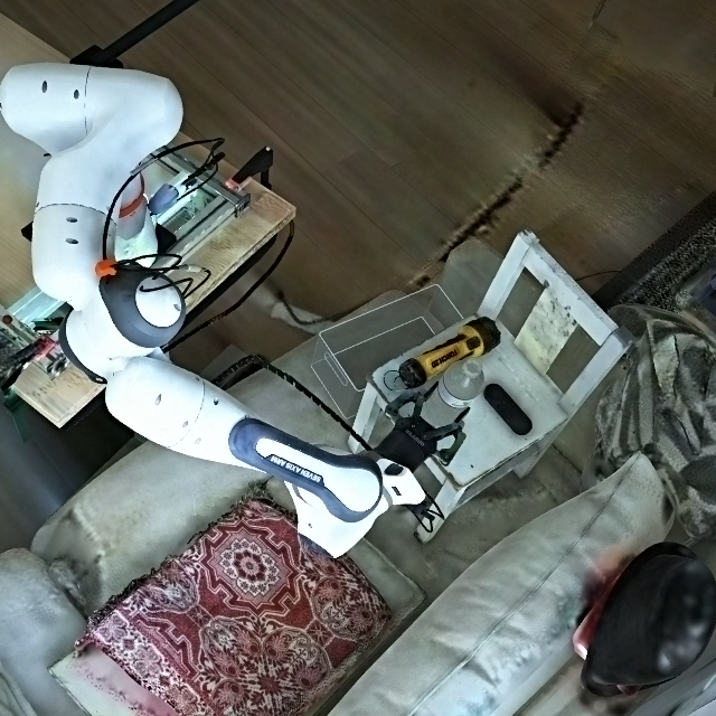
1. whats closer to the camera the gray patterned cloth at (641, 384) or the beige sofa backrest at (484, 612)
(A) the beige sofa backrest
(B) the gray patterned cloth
(A)
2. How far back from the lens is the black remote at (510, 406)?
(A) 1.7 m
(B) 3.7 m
(A)
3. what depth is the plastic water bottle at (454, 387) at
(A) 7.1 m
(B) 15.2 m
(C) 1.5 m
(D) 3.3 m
(C)
